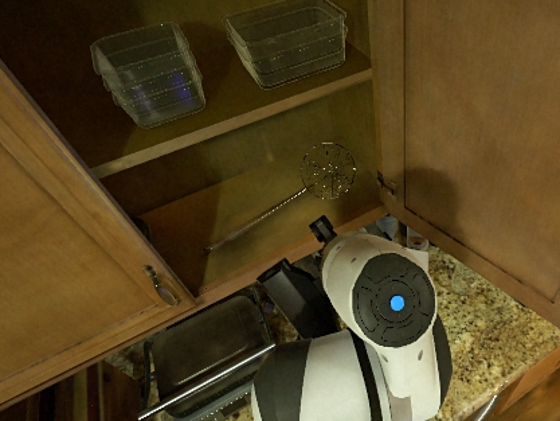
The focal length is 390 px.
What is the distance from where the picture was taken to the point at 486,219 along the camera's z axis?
1.908ft

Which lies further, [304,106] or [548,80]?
[304,106]

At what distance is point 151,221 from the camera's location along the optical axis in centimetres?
97.7

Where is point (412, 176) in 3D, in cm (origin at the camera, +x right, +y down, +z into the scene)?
(25.1, -6.3, 68.3)

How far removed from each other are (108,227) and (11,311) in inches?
7.31

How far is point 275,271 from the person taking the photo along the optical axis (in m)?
0.468

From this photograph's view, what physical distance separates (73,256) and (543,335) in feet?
3.797

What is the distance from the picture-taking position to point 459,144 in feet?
1.752

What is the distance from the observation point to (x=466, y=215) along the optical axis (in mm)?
619

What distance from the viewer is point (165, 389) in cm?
109.1

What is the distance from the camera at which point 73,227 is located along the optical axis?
597mm

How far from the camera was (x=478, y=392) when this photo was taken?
0.982 m

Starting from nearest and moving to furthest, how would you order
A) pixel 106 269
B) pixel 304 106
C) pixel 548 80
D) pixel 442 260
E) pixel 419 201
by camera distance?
pixel 548 80 < pixel 106 269 < pixel 419 201 < pixel 304 106 < pixel 442 260

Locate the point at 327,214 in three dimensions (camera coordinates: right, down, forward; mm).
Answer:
(113, 8, 865)

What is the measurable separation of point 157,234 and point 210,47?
417 mm

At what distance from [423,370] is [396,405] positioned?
3.8cm

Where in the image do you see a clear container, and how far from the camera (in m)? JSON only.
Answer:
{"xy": [297, 26], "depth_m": 0.711}

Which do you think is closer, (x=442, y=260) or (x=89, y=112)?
(x=89, y=112)
